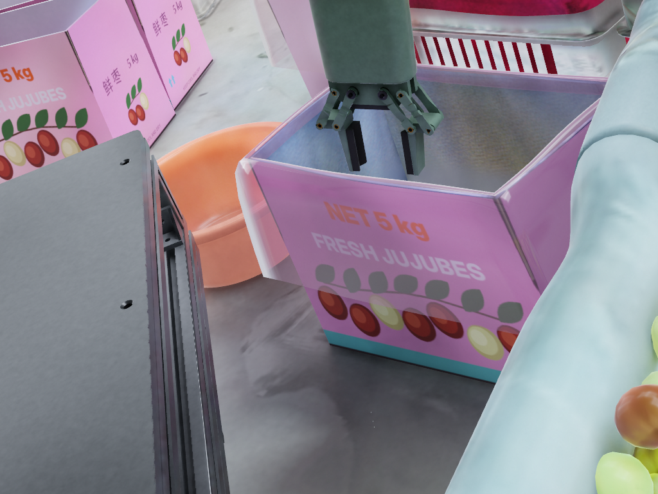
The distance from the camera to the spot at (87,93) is 1.772 m.
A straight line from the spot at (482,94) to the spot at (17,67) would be 0.920 m long.
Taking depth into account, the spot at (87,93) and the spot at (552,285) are 1.271 m apart.
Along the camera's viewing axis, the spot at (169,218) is 1.015 m out.
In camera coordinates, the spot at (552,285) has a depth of 0.640 m.
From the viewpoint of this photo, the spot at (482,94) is 1.153 m away.
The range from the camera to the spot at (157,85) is 1.942 m.
